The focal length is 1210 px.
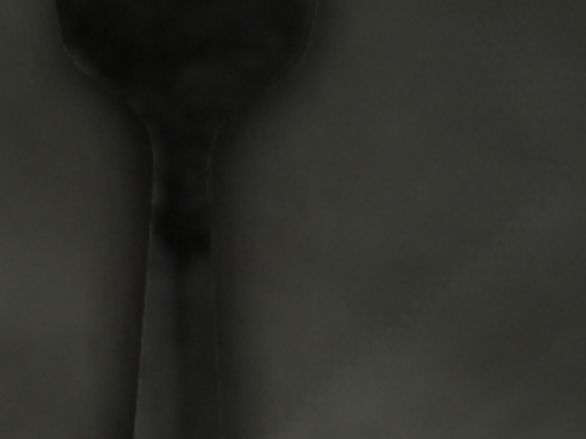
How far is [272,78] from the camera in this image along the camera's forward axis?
5.30 inches

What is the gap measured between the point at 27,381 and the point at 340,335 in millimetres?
42

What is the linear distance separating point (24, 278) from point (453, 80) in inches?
2.30

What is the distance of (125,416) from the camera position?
0.164 metres

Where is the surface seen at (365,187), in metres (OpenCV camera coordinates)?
(0.009, -0.004, 0.151)

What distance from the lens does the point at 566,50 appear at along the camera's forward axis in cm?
14.5

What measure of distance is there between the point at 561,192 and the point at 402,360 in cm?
3.1

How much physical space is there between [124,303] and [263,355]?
20mm

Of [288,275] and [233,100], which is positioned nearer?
[233,100]

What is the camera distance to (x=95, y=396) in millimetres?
162

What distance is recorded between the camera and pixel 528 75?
146mm

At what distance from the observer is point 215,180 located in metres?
0.148

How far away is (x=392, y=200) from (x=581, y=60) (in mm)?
28

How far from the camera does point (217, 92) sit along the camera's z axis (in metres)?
0.134

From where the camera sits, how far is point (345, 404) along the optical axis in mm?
168

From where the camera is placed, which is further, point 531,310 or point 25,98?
point 531,310

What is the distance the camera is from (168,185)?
0.445 ft

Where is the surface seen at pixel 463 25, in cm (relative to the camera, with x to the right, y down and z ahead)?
(2.0, -2.2, 14.1)

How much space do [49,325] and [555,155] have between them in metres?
0.067

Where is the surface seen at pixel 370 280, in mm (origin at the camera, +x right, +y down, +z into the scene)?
(10, 8, 158)
